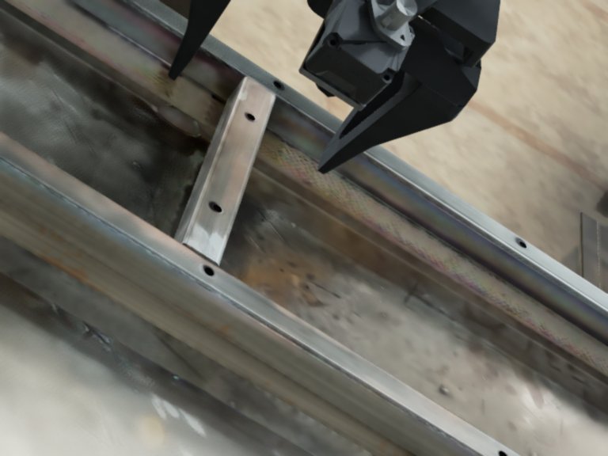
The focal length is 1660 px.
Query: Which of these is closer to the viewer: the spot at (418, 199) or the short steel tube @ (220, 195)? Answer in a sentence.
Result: The spot at (418, 199) and the short steel tube @ (220, 195) differ in depth, and the closer of them is the short steel tube @ (220, 195).
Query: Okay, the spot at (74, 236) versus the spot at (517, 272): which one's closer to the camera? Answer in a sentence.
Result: Between the spot at (74, 236) and the spot at (517, 272), the one that comes first in depth is the spot at (74, 236).
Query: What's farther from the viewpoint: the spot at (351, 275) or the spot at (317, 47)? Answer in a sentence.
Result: Of the spot at (351, 275) and the spot at (317, 47), the one farther from the camera is the spot at (351, 275).
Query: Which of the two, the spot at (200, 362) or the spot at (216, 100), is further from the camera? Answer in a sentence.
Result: Between the spot at (200, 362) and the spot at (216, 100), the one lying at greater depth is the spot at (216, 100).
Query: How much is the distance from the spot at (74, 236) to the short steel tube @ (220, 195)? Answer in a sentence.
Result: The Euclidean distance from the spot at (74, 236) to the short steel tube @ (220, 195) measures 0.069 m.
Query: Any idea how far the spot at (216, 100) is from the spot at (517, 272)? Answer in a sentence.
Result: Measured in 3D, the distance from the spot at (216, 100) to the spot at (517, 272) is 0.151 m.
